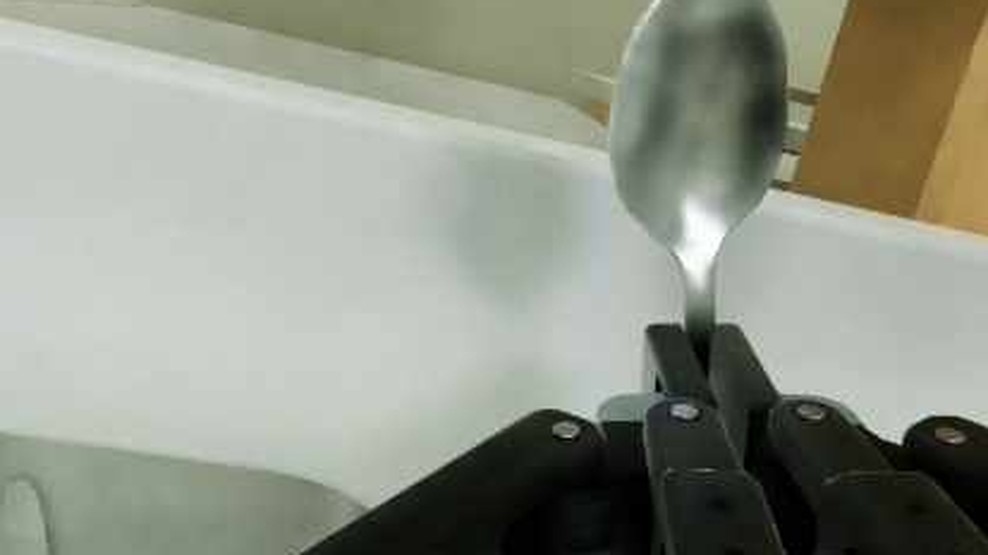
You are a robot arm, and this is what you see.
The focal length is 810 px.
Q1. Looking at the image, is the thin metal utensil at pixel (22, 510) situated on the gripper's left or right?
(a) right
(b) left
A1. (b)

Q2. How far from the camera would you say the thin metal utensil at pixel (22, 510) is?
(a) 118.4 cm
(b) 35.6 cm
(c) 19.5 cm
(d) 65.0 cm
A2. (b)

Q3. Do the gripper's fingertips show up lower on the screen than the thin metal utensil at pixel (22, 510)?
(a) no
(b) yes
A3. (a)

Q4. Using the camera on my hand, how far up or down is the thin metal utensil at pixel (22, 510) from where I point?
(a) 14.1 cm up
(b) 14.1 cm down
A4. (b)

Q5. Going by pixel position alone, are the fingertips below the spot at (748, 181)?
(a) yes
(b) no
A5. (a)

